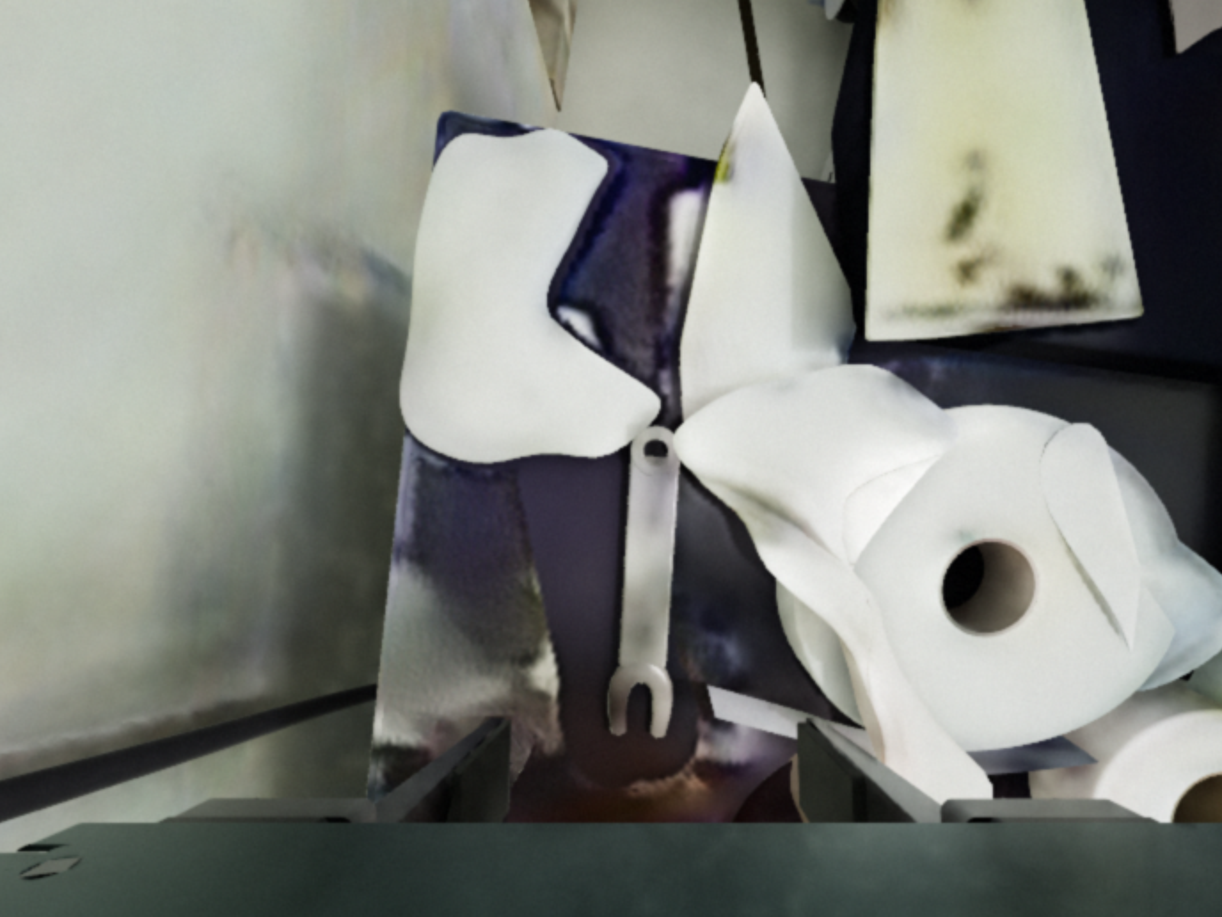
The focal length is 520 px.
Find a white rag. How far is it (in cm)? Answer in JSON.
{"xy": [462, 358], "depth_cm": 19.2}
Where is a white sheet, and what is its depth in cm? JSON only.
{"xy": [777, 265], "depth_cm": 19.8}
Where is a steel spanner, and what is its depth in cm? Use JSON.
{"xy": [652, 571], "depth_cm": 20.8}
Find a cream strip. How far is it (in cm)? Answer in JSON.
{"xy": [986, 102], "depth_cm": 16.9}
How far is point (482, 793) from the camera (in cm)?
12.0
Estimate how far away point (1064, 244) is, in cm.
17.4
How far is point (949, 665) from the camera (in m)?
0.188
